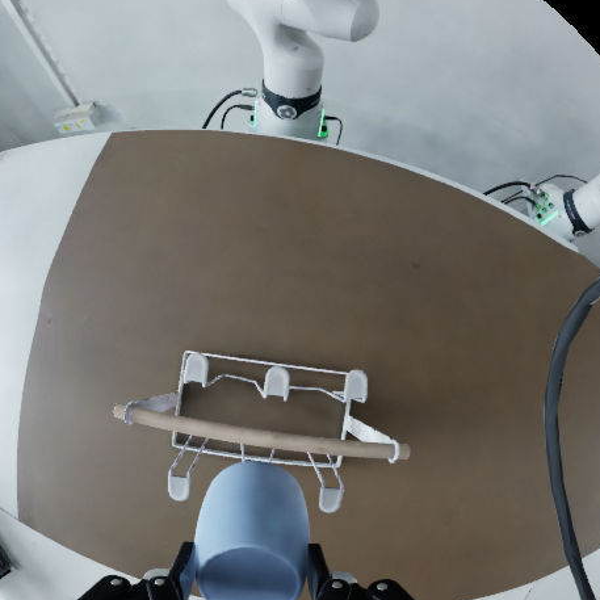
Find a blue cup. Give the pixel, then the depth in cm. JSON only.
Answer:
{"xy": [247, 584], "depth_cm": 9.5}

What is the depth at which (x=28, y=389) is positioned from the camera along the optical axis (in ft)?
1.11

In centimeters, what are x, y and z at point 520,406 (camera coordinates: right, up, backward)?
(41.0, -17.3, -43.2)

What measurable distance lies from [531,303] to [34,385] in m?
0.91

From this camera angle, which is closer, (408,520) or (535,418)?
(408,520)

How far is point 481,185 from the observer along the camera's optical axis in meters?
1.21

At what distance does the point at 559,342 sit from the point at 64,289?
554mm

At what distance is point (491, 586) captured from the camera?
330mm

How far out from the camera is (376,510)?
36.3 cm

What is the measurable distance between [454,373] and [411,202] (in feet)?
0.96

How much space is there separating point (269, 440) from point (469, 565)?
1.718 ft

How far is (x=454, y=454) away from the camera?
397mm

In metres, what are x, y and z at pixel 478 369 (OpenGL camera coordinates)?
(0.299, -0.104, -0.436)

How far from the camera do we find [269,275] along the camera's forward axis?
16.96 inches

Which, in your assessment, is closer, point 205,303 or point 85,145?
point 205,303

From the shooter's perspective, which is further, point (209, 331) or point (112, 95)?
point (112, 95)

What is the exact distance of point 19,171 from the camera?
0.44 metres

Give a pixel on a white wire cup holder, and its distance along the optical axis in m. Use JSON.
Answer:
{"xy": [384, 445], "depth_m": 0.221}

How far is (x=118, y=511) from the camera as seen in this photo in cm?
31.2
